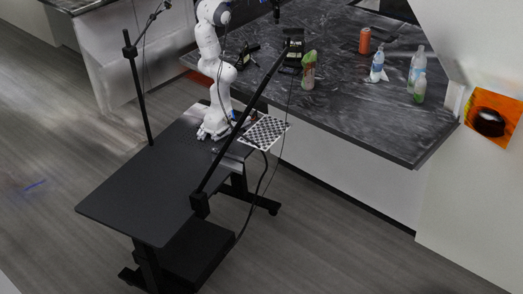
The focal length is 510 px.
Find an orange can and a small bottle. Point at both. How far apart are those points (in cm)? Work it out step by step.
Orange can: at (363, 39), depth ≈ 308.0 cm
Small bottle: at (418, 87), depth ≈ 264.4 cm
Offset across the image ≈ 39.6 cm
Depth offset = 308.0 - 264.4 = 43.6 cm
Straight-line distance = sqrt(offset across the image^2 + depth offset^2) = sqrt(39.6^2 + 43.6^2) = 58.9 cm
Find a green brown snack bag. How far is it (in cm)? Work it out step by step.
Location: (308, 84)
Edge pixels: (305, 90), (309, 51)
Size in the image = sqrt((309 - 305)^2 + (90 - 51)^2) = 39 px
Physical size ≈ 21.5 cm
Distance from the camera = focal length * physical size / size in the image = 510 * 21.5 / 39 = 281.2 cm
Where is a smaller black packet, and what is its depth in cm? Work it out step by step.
Location: (243, 54)
Edge pixels: (239, 71), (248, 46)
Size in the image = sqrt((248 - 239)^2 + (71 - 46)^2) = 27 px
Physical size ≈ 16.7 cm
Distance from the camera = focal length * physical size / size in the image = 510 * 16.7 / 27 = 315.4 cm
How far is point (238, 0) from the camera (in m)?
2.596
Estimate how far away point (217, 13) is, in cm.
249.4
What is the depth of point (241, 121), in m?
2.275
